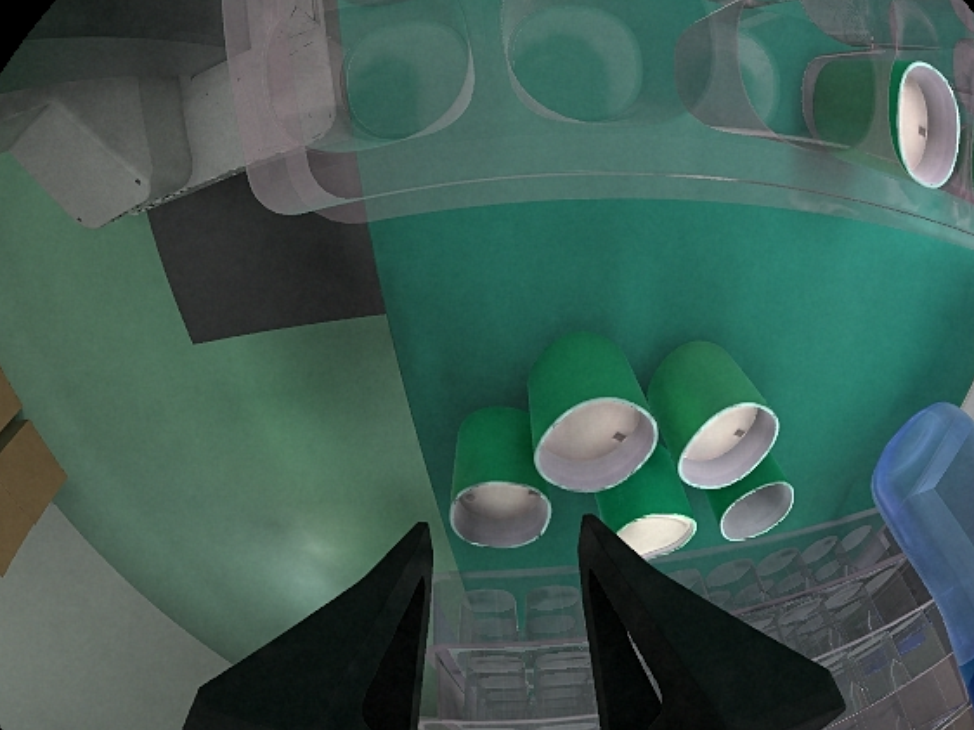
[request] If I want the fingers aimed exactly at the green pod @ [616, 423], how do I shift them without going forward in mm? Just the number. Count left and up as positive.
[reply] [-29, 29]
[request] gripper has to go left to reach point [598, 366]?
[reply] No.
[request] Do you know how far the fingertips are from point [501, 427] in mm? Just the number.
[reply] 31
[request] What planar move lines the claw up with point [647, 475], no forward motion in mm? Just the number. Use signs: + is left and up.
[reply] [-45, 5]
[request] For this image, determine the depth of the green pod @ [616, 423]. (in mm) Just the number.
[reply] 107
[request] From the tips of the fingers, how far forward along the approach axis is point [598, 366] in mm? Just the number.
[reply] 10
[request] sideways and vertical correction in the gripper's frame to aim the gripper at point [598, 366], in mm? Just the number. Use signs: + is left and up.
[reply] [-23, 45]
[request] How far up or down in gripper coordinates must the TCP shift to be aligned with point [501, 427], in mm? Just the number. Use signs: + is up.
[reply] 21
